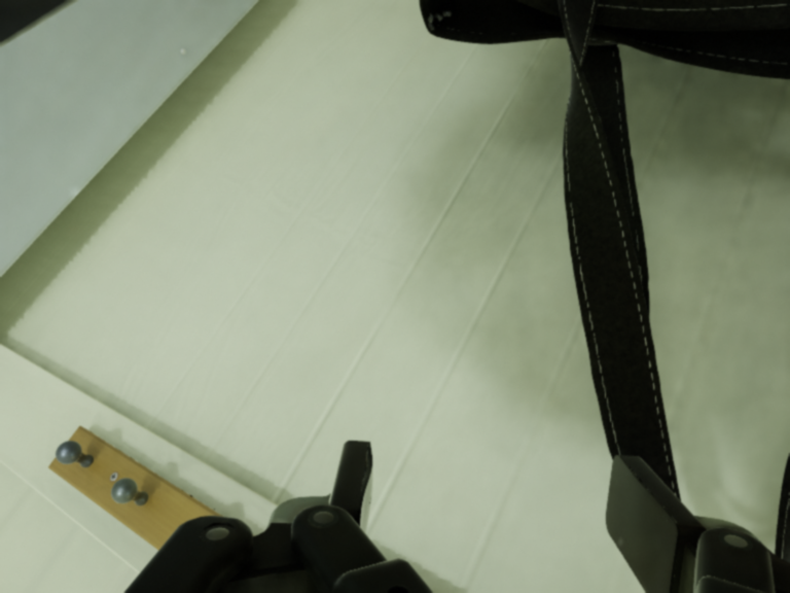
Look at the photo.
**Need the vertical delta between the gripper's pointing axis and pixel 497,528 in tool coordinates. Give it in inches.**
5.7 down

**How far is it, along the gripper's heading, from the fingertips to pixel 619,286, in inches? Number only.**
5.9

**Where does pixel 531,374 sit, left or right, with respect to the gripper?**
right

